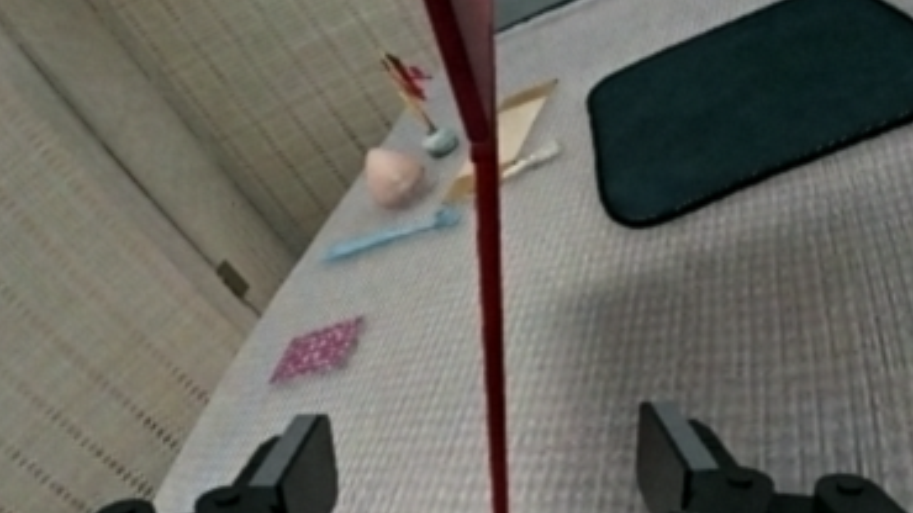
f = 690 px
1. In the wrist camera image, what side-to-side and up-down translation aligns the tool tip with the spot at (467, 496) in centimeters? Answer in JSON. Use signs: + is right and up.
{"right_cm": -1.1, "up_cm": -11.6}
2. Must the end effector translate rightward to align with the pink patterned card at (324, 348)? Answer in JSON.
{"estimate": false}
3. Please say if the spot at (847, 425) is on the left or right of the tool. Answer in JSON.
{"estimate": "right"}
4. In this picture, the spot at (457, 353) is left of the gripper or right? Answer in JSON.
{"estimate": "left"}
